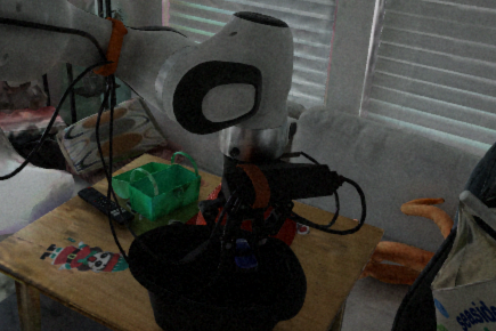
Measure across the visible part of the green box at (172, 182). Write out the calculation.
Real size ≈ 15.2 cm
Endpoints: (130, 200), (198, 172)
Apparent size = √((198 - 130)² + (200 - 172)²) = 74 px
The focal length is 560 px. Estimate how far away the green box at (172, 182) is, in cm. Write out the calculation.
Depth = focal length · real size / apparent size = 560 · 15.2 / 74 = 115.0 cm
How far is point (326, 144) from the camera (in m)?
2.039
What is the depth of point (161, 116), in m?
2.554
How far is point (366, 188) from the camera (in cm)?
197.3
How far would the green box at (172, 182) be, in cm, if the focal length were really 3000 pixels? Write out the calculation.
Depth = focal length · real size / apparent size = 3000 · 15.2 / 74 = 616.2 cm
